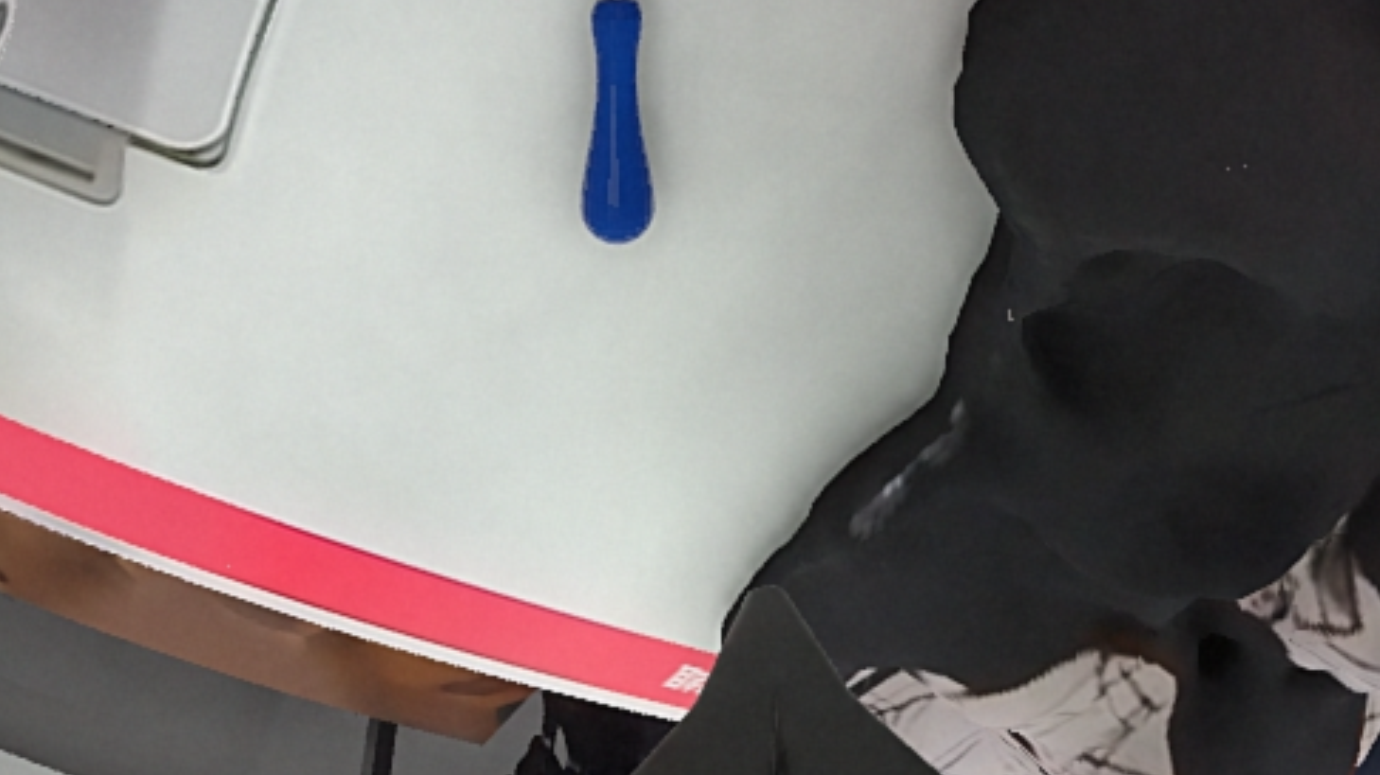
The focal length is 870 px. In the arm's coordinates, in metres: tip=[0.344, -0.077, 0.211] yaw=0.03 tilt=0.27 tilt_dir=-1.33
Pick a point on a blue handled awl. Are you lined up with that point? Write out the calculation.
Blue handled awl: pixel (617, 188)
Spot straight below the gripper: (704, 107)
Offset right in the image ≈ -0.025 m
Offset up in the image ≈ -0.012 m
Image right, in the arm's axes = (cos(yaw), sin(yaw)) = (cos(0.03), sin(0.03)) = (1.000, 0.030)
Image up, in the arm's axes = (-sin(yaw), cos(yaw)) = (-0.030, 1.000)
Move = offset right × image right + offset up × image up = -0.025 × (1.000, 0.030) + (-0.012) × (-0.030, 1.000) = (-0.025, -0.013) m
New position = tip + move = (0.344, -0.077) + (-0.025, -0.013) = (0.319, -0.090) m
Distance to move = √((-0.025)² + (-0.013)²) = 0.028 m
Lined up (within 0.02 m)? 0.028 ≥ 0.02, so no
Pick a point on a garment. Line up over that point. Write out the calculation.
Garment: pixel (1242, 120)
Spot straight below the gripper: (704, 107)
Offset right in the image ≈ 0.113 m
Offset up in the image ≈ 0.032 m
Image right, in the arm's axes = (cos(yaw), sin(yaw)) = (cos(0.03), sin(0.03)) = (1.000, 0.030)
Image up, in the arm's axes = (-sin(yaw), cos(yaw)) = (-0.030, 1.000)
Move = offset right × image right + offset up × image up = 0.113 × (1.000, 0.030) + 0.032 × (-0.030, 1.000) = (0.112, 0.035) m
New position = tip + move = (0.344, -0.077) + (0.112, 0.035) = (0.456, -0.042) m
Distance to move = √(0.112² + 0.035²) = 0.117 m
Lined up to begin with (within 0.02 m)? 0.117 ≥ 0.02, so no
